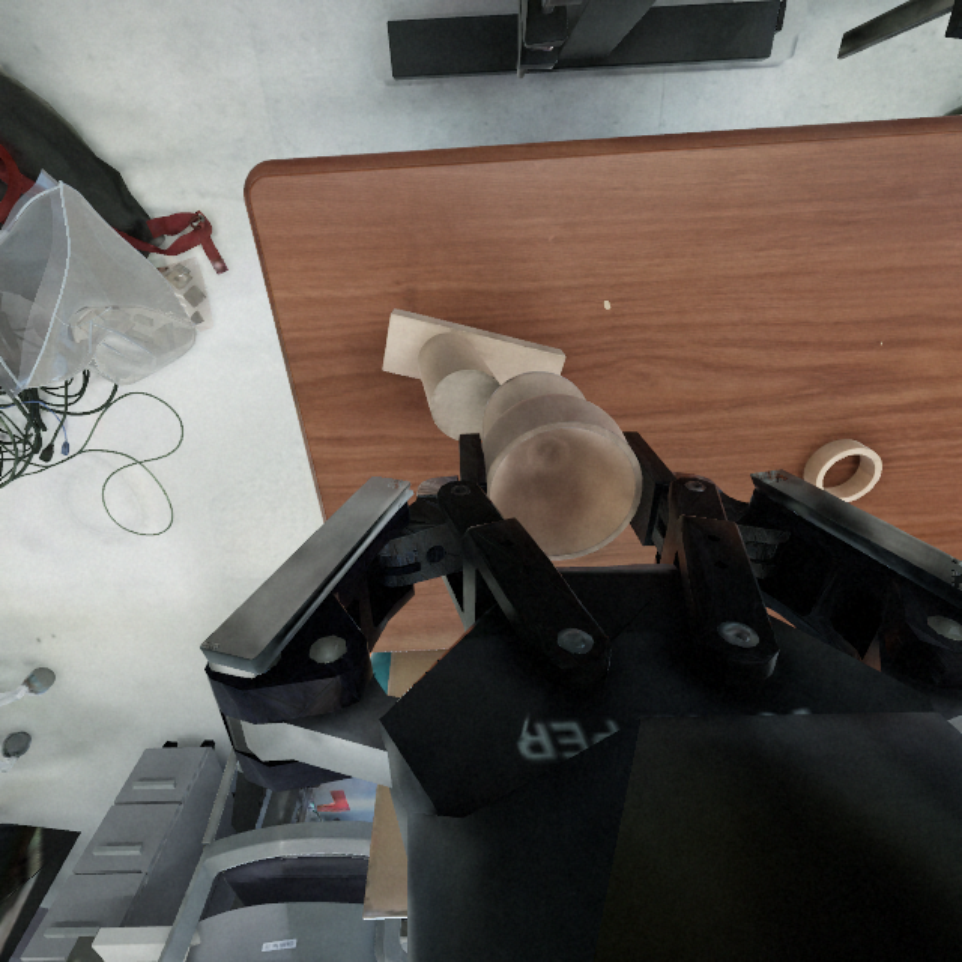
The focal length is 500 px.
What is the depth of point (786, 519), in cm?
11.7
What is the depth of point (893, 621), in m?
0.091
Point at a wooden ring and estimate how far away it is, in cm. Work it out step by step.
Pixel: (874, 472)
Endpoints: (814, 452), (875, 483)
Size in the image = √((875 − 814)² + (483 − 452)²) = 68 px
Real size ≈ 4.3 cm
Depth = focal length × real size ÷ size in the image = 500 × 4.3 ÷ 68 = 31.6 cm
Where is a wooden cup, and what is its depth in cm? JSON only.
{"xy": [567, 457], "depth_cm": 17.0}
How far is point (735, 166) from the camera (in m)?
0.255
